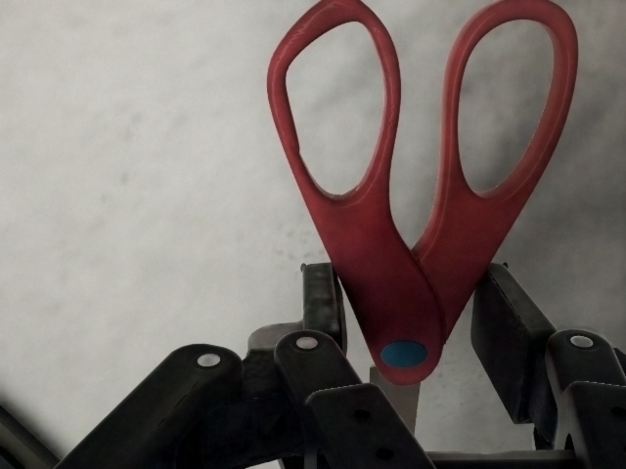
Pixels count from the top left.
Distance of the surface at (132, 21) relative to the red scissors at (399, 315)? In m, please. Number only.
0.120
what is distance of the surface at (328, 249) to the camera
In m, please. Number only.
0.158
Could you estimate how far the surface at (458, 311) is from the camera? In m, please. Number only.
0.165
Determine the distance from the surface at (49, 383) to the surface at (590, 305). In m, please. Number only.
0.200
